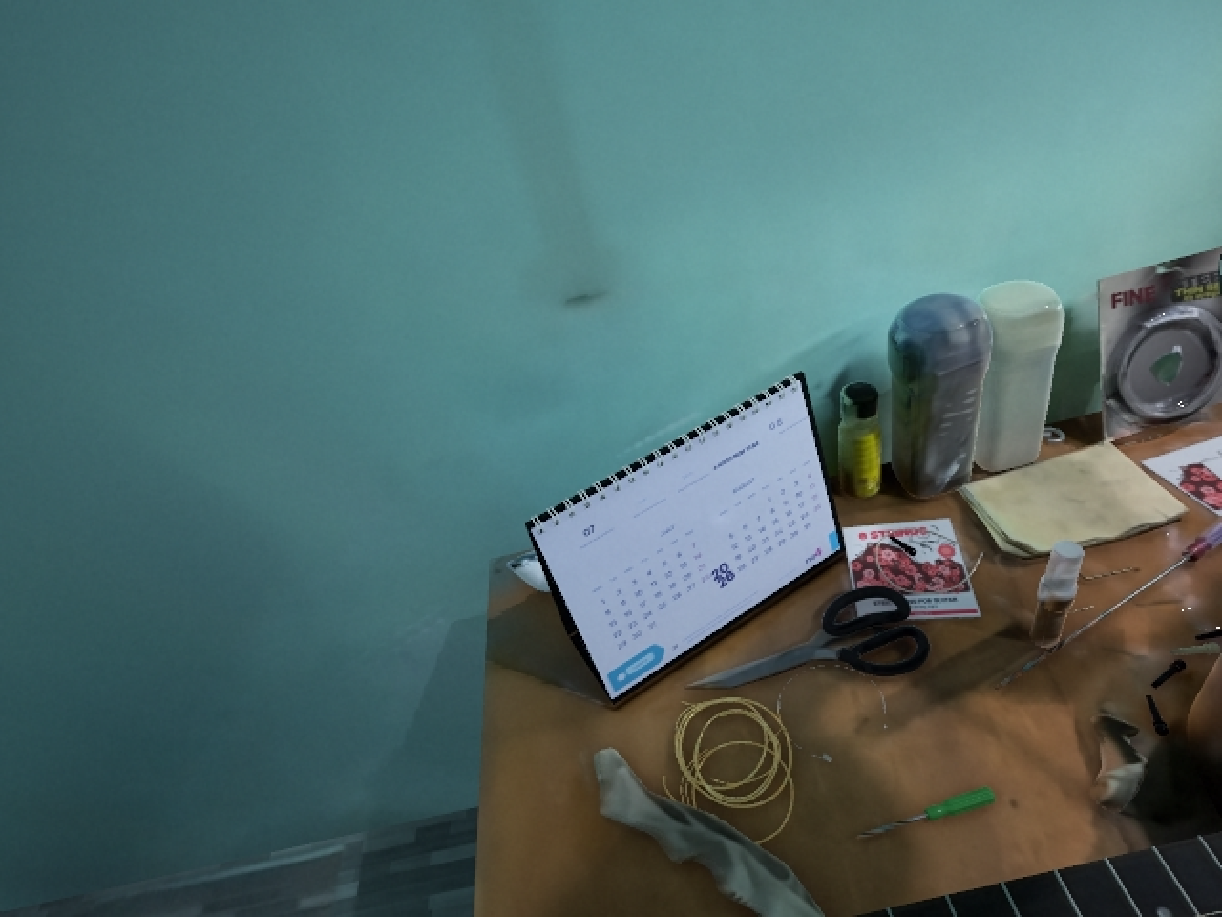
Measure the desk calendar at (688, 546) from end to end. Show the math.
Physical span: about 25.4 cm
Opposite edges: (561, 617), (826, 470)
Apparent span = sqrt((826 - 561)^2 + (617 - 470)^2) = 303 px
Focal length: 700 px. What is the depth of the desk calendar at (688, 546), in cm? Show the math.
Depth = focal length * physical span / apparent span = 700 * 25.4 / 303 = 58.7 cm
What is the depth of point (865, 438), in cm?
63.1
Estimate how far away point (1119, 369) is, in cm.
61.5
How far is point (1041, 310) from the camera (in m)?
0.56
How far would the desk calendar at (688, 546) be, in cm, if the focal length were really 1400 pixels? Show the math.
Depth = focal length * physical span / apparent span = 1400 * 25.4 / 303 = 117.4 cm
